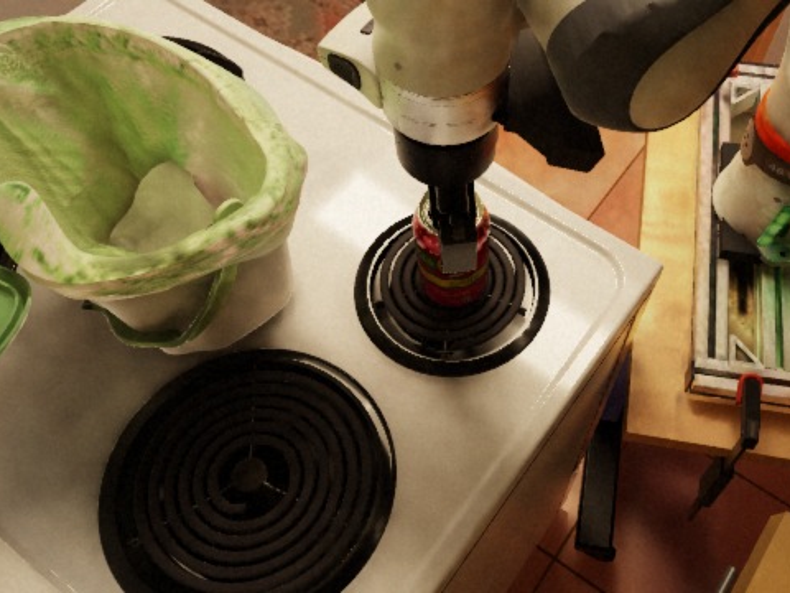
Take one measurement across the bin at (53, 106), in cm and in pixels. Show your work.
Real span ≈ 25.6 cm
Opposite edges: (137, 28), (137, 345)
Apparent span = 345 − 28 = 317 px
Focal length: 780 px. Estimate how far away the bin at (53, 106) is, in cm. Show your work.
Distance from the camera = focal length × real span ÷ apparent span = 780 × 25.6 ÷ 317 = 63.0 cm
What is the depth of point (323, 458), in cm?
67.0
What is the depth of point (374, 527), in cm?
64.9
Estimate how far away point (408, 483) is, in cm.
67.3
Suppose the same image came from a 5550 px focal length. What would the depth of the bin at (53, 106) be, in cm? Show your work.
Distance from the camera = focal length × real span ÷ apparent span = 5550 × 25.6 ÷ 317 = 448.2 cm
